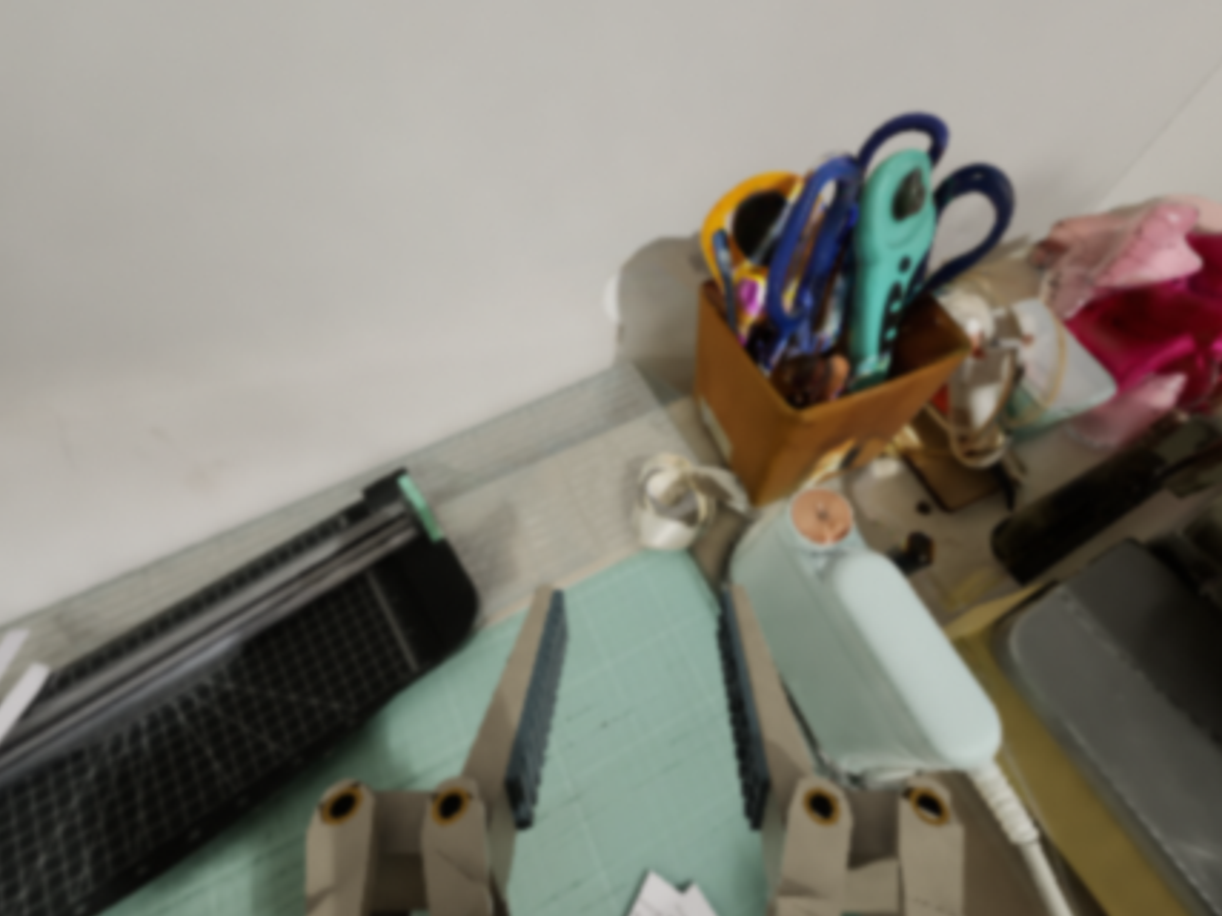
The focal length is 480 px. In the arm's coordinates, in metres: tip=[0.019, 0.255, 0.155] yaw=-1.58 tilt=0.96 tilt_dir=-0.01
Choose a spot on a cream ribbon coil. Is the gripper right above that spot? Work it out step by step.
Cream ribbon coil: at (656, 536)
Where the gripper would land: (646, 667)
Gap right in the image ≈ 0.007 m
Gap up in the image ≈ 0.089 m
Image right, in the arm's axes = (cos(yaw), sin(yaw)) = (cos(-1.58), sin(-1.58)) = (-0.009, -1.000)
Image up, in the arm's axes = (-sin(yaw), cos(yaw)) = (1.000, -0.009)
Move = gap right * image right + gap up * image up = 0.007 * (-0.009, -1.000) + 0.089 * (1.000, -0.009) = (0.089, -0.008) m
Goal = tip + move = (0.019, 0.255) + (0.089, -0.008) = (0.108, 0.247) m
Distance to move = sqrt(0.089^2 + (-0.008)^2) = 0.089 m
Lined up (within 0.02 m)? 0.089 >= 0.02, so no
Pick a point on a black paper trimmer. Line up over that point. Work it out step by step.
Black paper trimmer: at (356, 591)
Where the gripper would land: (646, 667)
Gap right in the image ≈ -0.200 m
Gap up in the image ≈ 0.048 m
Image right, in the arm's axes = (cos(yaw), sin(yaw)) = (cos(-1.58), sin(-1.58)) = (-0.009, -1.000)
Image up, in the arm's axes = (-sin(yaw), cos(yaw)) = (1.000, -0.009)
Move = gap right * image right + gap up * image up = -0.200 * (-0.009, -1.000) + 0.048 * (1.000, -0.009) = (0.050, 0.200) m
Goal = tip + move = (0.019, 0.255) + (0.050, 0.200) = (0.069, 0.455) m
Distance to move = sqrt(0.050^2 + 0.200^2) = 0.206 m
Lined up already (within 0.02 m)? 0.206 >= 0.02, so no
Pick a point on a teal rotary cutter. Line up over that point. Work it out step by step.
Teal rotary cutter: at (888, 218)
Where the gripper would land: (646, 667)
Gap right in the image ≈ 0.133 m
Gap up in the image ≈ 0.218 m
Image right, in the arm's axes = (cos(yaw), sin(yaw)) = (cos(-1.58), sin(-1.58)) = (-0.009, -1.000)
Image up, in the arm's axes = (-sin(yaw), cos(yaw)) = (1.000, -0.009)
Move = gap right * image right + gap up * image up = 0.133 * (-0.009, -1.000) + 0.218 * (1.000, -0.009) = (0.217, -0.135) m
Goal = tip + move = (0.019, 0.255) + (0.217, -0.135) = (0.236, 0.120) m
Distance to move = sqrt(0.217^2 + (-0.135)^2) = 0.256 m
Lined up already (within 0.02 m)? 0.256 >= 0.02, so no
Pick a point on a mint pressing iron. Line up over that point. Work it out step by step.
Mint pressing iron: at (877, 722)
Where the gripper would land: (646, 667)
Gap right in the image ≈ 0.117 m
Gap up in the image ≈ -0.032 m
Image right, in the arm's axes = (cos(yaw), sin(yaw)) = (cos(-1.58), sin(-1.58)) = (-0.009, -1.000)
Image up, in the arm's axes = (-sin(yaw), cos(yaw)) = (1.000, -0.009)
Move = gap right * image right + gap up * image up = 0.117 * (-0.009, -1.000) + (-0.032) * (1.000, -0.009) = (-0.033, -0.117) m
Goal = tip + move = (0.019, 0.255) + (-0.033, -0.117) = (-0.014, 0.138) m
Distance to move = sqrt((-0.033)^2 + (-0.117)^2) = 0.122 m
Lined up already (within 0.02 m)? 0.122 >= 0.02, so no
